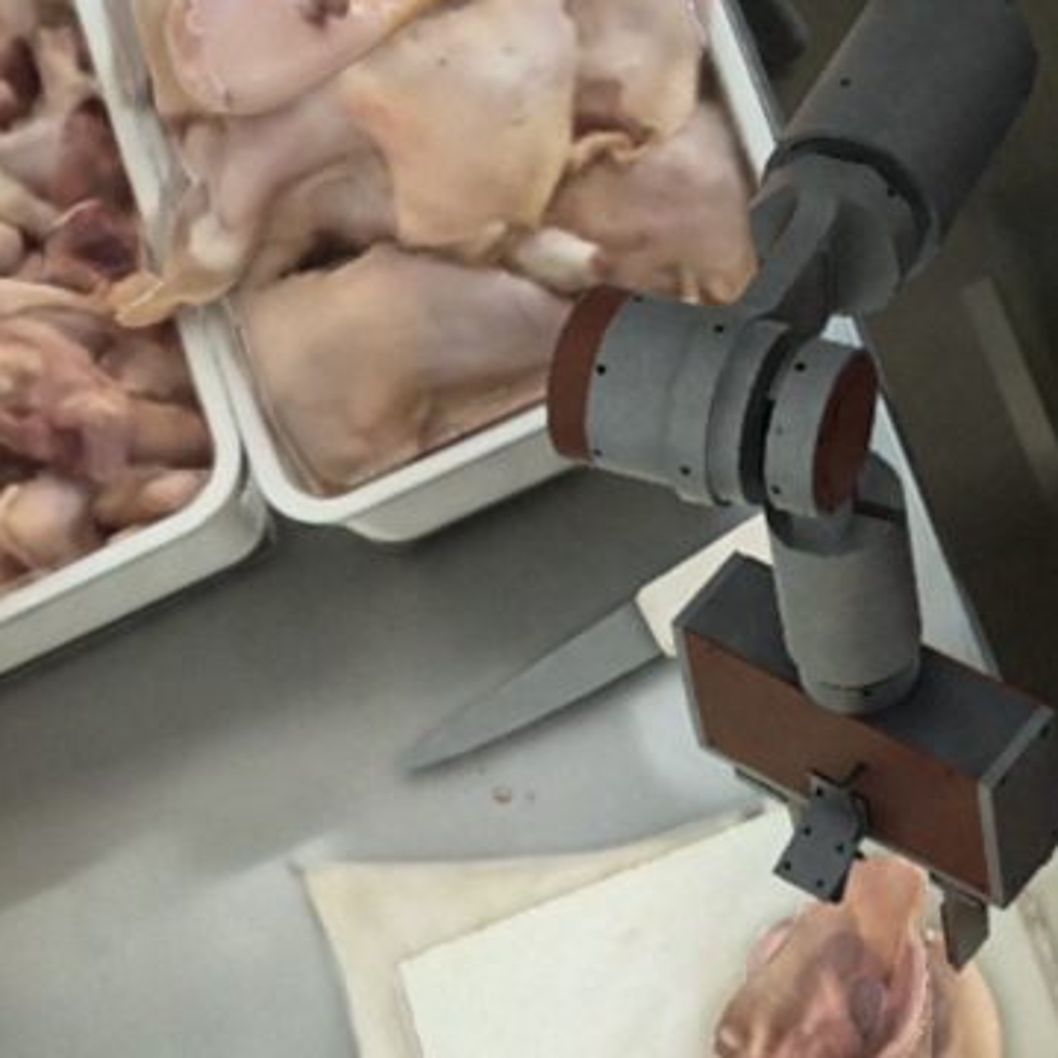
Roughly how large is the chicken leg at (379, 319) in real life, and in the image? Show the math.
Real size ~ 12.0 cm
Edges: (314, 194), (437, 431)
Size in the image = sqrt((437 - 314)**2 + (431 - 194)**2) = 267 px
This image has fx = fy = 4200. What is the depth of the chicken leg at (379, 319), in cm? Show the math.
Distance = focal length * real size / size in the image = 4200 * 12.0 / 267 = 188.8 cm
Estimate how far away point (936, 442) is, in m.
2.935
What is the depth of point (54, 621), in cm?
199.6
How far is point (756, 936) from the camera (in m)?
1.866
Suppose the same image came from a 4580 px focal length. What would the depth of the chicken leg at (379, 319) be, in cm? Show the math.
Distance = focal length * real size / size in the image = 4580 * 12.0 / 267 = 205.8 cm
